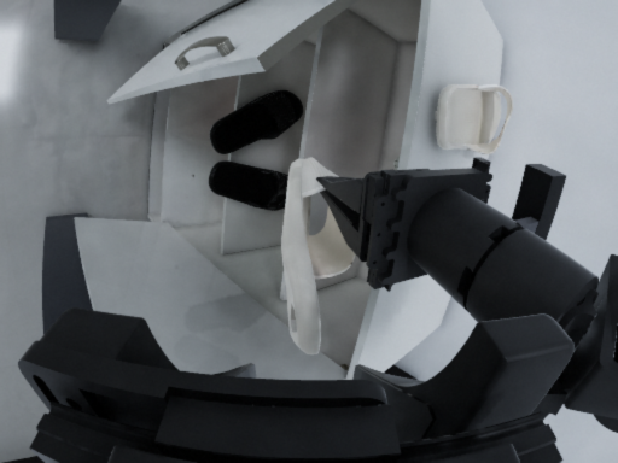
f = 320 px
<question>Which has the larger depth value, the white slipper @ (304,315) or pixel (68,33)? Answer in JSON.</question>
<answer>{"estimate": "pixel (68,33)"}</answer>
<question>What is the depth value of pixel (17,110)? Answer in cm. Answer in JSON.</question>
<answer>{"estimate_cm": 56.3}</answer>
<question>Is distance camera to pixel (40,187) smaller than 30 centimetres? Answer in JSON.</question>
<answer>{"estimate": false}</answer>
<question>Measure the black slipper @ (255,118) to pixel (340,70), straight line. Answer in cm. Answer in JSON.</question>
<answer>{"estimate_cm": 25.5}</answer>
